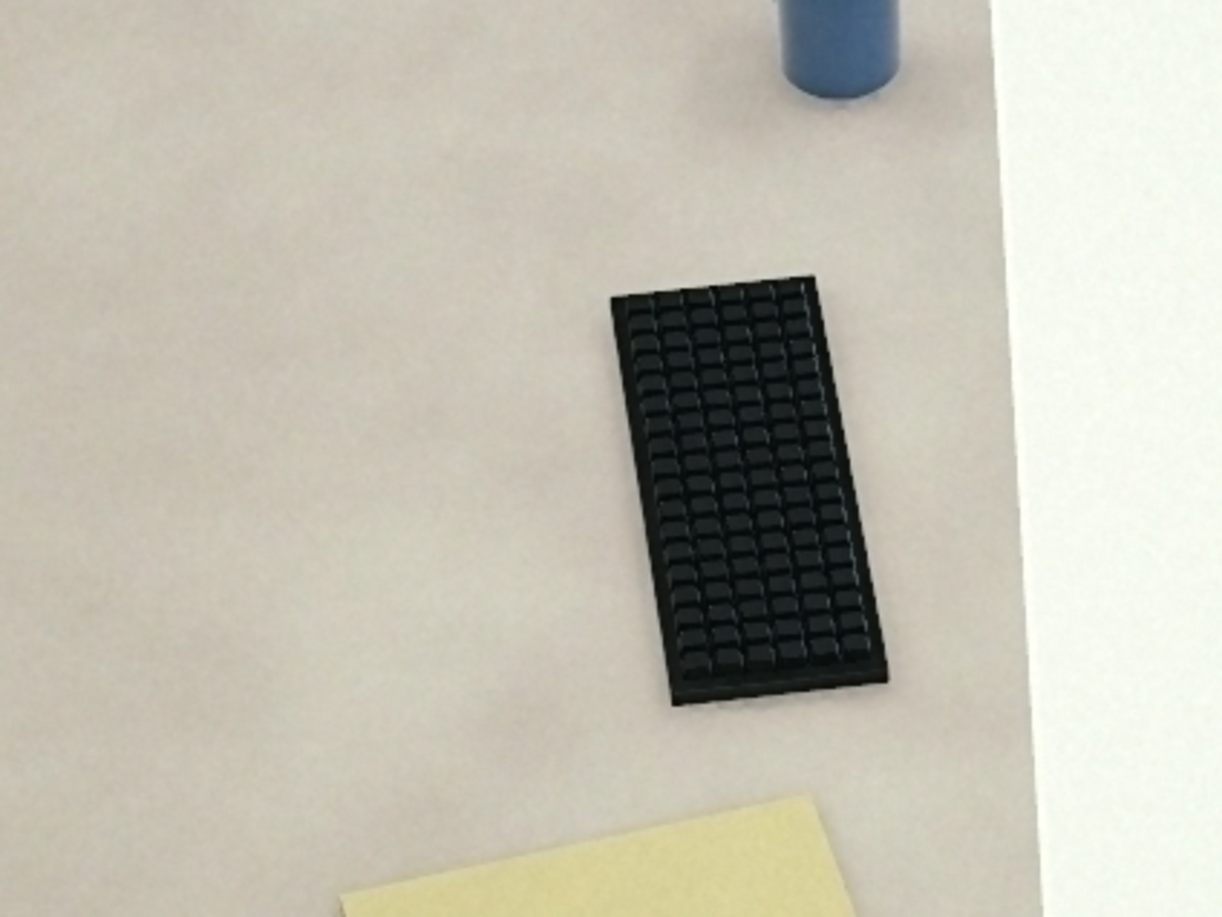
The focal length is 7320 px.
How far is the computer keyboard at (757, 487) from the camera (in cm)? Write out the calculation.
Physical span ~ 13.1 cm
Edge pixels: (639, 506), (852, 473)
Span in pixels = sqrt((852 - 639)**2 + (506 - 473)**2) = 216 px
Depth = focal length * physical span / span in pixels = 7320 * 13.1 / 216 = 443.9 cm
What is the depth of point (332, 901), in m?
4.209
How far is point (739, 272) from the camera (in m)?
4.606
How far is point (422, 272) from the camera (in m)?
4.616
